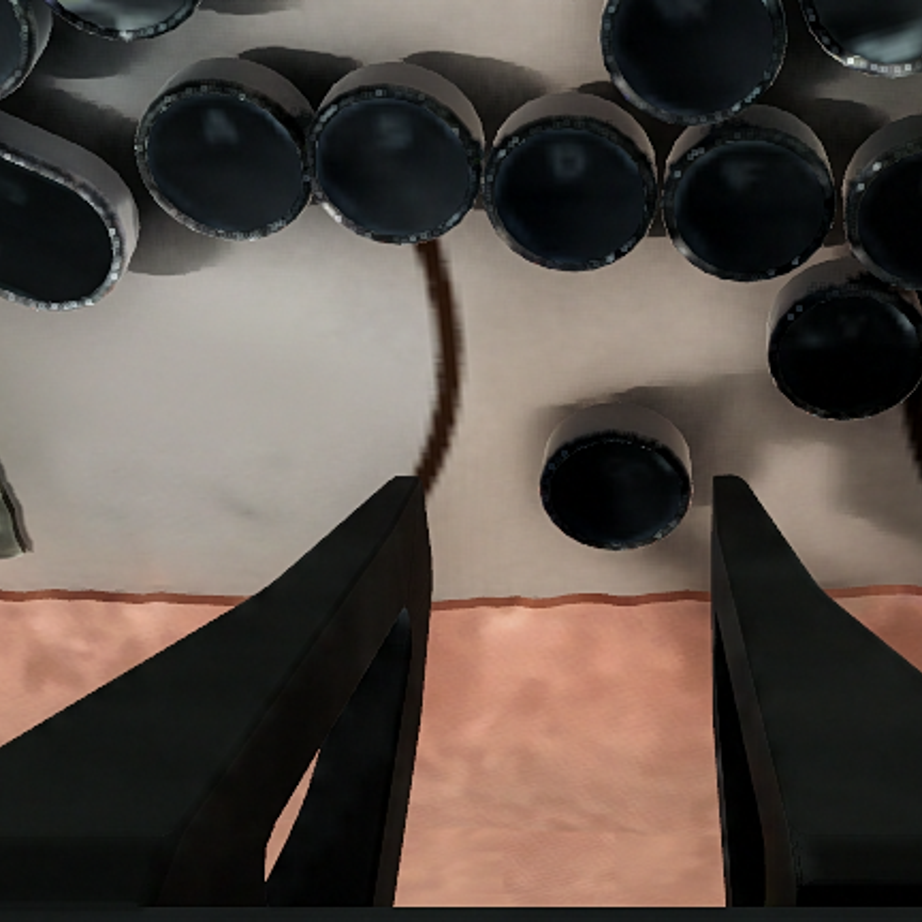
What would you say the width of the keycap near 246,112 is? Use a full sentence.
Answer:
The real-world width of the keycap near 246,112 is close to 1.6 centimetres.
